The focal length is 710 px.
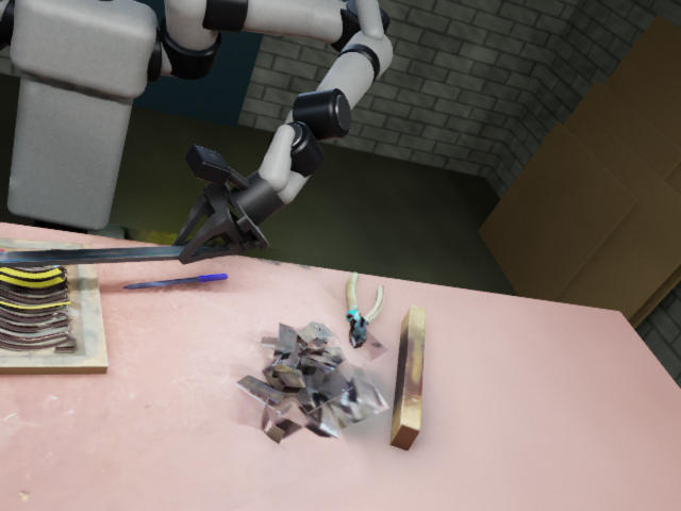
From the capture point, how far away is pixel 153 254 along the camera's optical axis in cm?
85.8

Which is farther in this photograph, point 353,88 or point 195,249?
point 353,88

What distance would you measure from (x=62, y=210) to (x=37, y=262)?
1.593ft

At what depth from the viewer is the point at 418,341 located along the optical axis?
1.00 m

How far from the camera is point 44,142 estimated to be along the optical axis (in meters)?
1.16

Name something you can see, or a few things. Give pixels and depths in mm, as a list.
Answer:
- long wooden block (404, 419): 858 mm
- grey metal scraps (322, 363): 912 mm
- pliers (354, 317): 1033 mm
- flat steel bar (77, 256): 810 mm

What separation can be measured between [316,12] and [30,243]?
0.54m

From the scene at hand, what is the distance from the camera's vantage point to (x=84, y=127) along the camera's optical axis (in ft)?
3.78

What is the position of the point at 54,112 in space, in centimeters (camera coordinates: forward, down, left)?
(112.9, -22.8, 45.5)

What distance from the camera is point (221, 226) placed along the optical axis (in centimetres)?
84.5

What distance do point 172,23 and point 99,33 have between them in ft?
0.35

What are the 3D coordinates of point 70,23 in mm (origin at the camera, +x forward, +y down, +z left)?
(1023, -334, 389)

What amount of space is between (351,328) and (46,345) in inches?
16.20

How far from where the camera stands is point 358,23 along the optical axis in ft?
3.57

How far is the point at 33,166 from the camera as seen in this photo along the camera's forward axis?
1.18 m

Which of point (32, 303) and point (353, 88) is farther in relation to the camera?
point (353, 88)

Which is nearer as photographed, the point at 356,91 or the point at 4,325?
the point at 4,325

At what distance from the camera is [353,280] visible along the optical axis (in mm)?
1101
